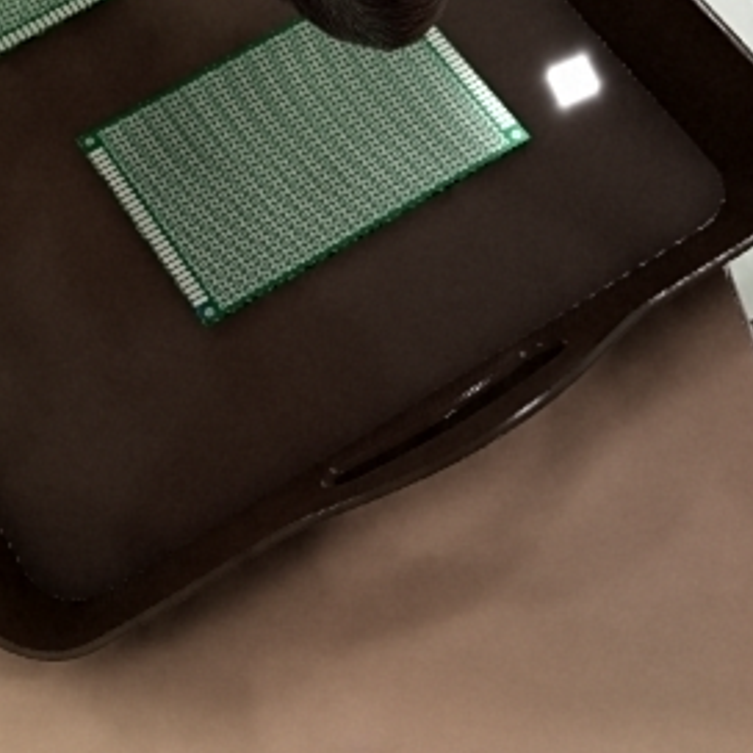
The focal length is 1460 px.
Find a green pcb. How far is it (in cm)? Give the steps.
Location: (283, 164)
Endpoints: (141, 233), (456, 50)
Apparent size = sqrt((456 - 141)**2 + (233 - 50)**2) = 364 px
Actual size ~ 12.0 cm
Depth = focal length * actual size / apparent size = 1460 * 12.0 / 364 = 48.1 cm
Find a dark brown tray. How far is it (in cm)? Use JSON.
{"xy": [117, 419], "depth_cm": 42.9}
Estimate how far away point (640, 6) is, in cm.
46.5
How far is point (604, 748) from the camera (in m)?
0.391
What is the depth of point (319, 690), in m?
0.400
